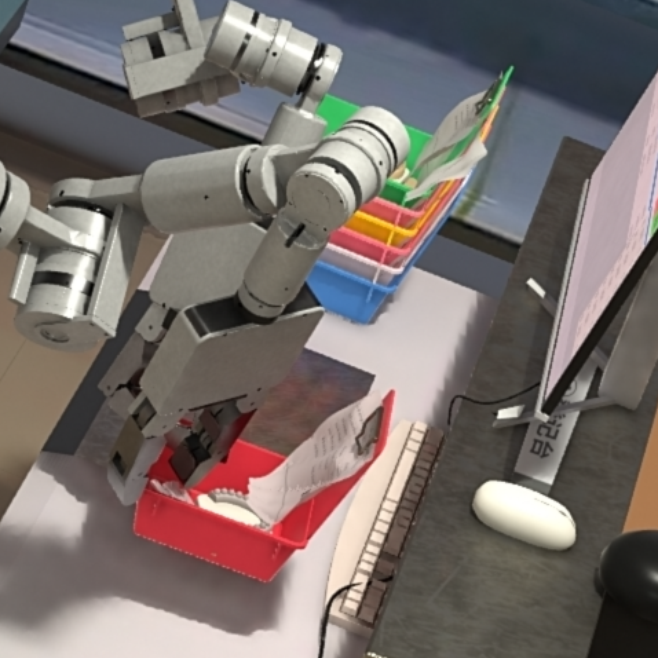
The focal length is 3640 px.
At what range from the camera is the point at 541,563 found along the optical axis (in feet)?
11.695

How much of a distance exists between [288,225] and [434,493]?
38.5 centimetres

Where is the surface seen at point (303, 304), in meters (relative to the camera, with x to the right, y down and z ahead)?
(-0.024, -0.023, 3.488)

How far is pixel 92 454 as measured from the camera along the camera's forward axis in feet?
12.907

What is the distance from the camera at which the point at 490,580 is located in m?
3.511

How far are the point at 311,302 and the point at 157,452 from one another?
0.730ft

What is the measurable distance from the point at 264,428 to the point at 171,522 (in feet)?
1.407

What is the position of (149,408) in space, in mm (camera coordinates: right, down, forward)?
(-174, 77, 3522)

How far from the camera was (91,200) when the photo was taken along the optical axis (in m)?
3.537

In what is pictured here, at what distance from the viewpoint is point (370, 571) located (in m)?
3.871

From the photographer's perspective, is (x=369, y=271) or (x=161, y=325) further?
(x=369, y=271)

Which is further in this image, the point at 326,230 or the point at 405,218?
the point at 405,218

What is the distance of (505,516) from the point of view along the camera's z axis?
11.747 ft

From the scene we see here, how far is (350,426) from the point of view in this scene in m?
3.720

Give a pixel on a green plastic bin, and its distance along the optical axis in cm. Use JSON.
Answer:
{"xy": [457, 125], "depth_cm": 430.5}

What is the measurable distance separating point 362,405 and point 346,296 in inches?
24.32

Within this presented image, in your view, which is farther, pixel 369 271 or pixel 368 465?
pixel 369 271

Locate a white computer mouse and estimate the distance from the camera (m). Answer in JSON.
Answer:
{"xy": [514, 512], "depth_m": 3.579}

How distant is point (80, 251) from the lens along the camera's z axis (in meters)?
3.512
